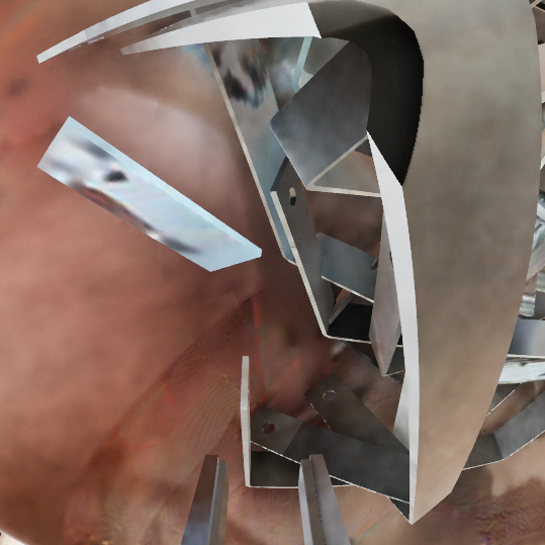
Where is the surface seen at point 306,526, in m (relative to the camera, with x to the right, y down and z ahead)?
(0.010, 0.070, 0.082)

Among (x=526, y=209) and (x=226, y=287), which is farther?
(x=226, y=287)

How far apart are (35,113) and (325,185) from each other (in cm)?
7.1

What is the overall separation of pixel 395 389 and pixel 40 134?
0.18 m

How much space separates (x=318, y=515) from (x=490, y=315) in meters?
0.08

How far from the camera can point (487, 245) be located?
2.4 centimetres

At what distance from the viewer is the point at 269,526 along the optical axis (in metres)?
0.15

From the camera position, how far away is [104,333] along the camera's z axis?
0.11 metres

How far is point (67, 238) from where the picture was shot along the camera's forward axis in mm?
91

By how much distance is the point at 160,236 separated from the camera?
7.9cm

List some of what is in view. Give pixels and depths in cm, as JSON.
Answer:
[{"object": "bracket", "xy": [434, 139], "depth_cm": 1.6}]

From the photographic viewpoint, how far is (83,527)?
4.13 inches

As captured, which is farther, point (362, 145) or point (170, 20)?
point (362, 145)

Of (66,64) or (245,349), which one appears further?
(245,349)

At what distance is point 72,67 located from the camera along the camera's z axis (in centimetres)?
6.4

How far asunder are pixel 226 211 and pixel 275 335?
6.0 cm

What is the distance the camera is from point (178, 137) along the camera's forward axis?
0.322 feet

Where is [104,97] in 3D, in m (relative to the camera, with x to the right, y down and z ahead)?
(-0.042, -0.044, 0.076)
